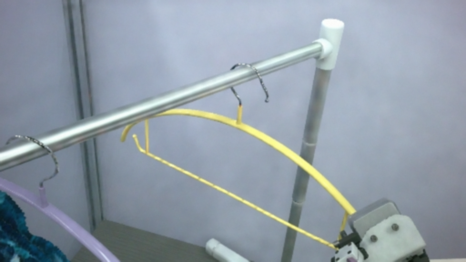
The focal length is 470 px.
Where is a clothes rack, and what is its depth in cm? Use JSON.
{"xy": [72, 133], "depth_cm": 40.1}
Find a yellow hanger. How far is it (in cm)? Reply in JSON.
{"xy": [283, 150], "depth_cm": 55.0}
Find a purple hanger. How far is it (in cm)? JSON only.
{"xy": [98, 250], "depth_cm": 40.9}
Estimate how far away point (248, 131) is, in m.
0.568
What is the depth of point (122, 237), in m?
1.045
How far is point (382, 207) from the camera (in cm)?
37.8
